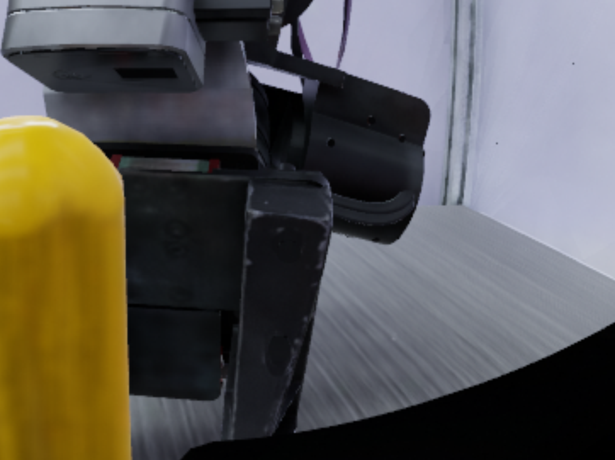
**Question:** Let me check the distance from the yellow screwdriver at pixel [0, 252] to the point at [112, 326].
**Answer:** 12 mm.

**Question:** For this image, is the yellow screwdriver at pixel [0, 252] less than 80 mm away from the camera?
**Answer:** Yes.

**Question:** how far away is the point at [112, 326] from the camera in this shot
**Answer:** 46 mm.

**Question:** what depth is the point at [240, 372] at
**Answer:** 163 mm.

**Question:** Where along the depth axis is the point at [566, 330], counting from the camera?
**Answer:** 376 mm.

**Question:** Quick one: the point at [296, 114] or the point at [153, 58], which is farther out from the camera?
**Answer:** The point at [296, 114].

**Question:** How far away from the viewer does the point at [369, 85] sit?
**Answer:** 256 mm.

**Question:** What's the 3D distance the point at [369, 85] to the point at [296, 114]?
**Answer:** 35 mm.

